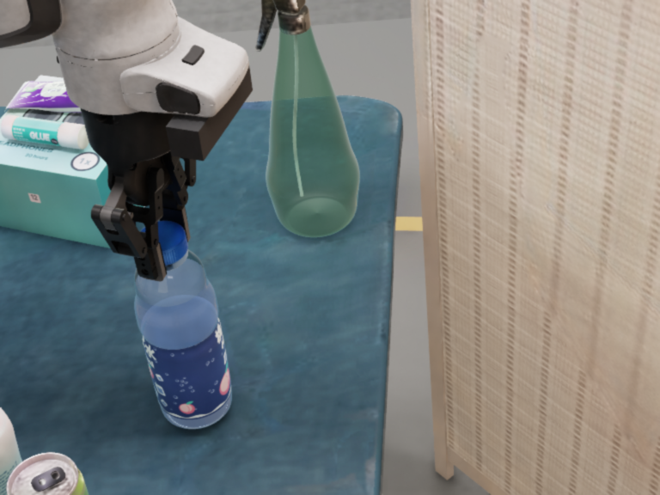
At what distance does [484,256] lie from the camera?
1574 mm

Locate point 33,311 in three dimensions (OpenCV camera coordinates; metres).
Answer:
(-0.301, 0.065, 1.236)

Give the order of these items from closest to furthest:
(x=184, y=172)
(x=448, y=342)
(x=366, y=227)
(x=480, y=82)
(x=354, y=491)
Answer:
(x=184, y=172) → (x=354, y=491) → (x=366, y=227) → (x=480, y=82) → (x=448, y=342)

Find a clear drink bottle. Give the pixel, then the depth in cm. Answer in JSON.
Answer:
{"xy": [191, 316], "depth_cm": 100.4}

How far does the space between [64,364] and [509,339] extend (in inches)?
26.33

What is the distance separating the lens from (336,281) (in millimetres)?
1235

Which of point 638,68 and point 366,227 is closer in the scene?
point 638,68

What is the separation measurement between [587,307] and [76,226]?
1.993 feet

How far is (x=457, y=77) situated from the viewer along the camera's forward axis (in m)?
1.435

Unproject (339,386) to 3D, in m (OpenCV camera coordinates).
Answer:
(0.009, 0.129, 1.127)

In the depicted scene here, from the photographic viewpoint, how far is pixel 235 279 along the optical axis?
49.15 inches

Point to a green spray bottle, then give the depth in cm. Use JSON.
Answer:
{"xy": [323, 176], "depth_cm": 122.6}

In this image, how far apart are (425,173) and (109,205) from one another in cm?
74.7

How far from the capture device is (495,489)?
1857mm

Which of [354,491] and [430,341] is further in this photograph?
[430,341]

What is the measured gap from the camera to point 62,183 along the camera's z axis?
1.255 meters

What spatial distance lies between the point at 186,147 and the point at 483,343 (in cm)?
91.4

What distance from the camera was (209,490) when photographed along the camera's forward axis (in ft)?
3.440

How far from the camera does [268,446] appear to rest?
1080 millimetres
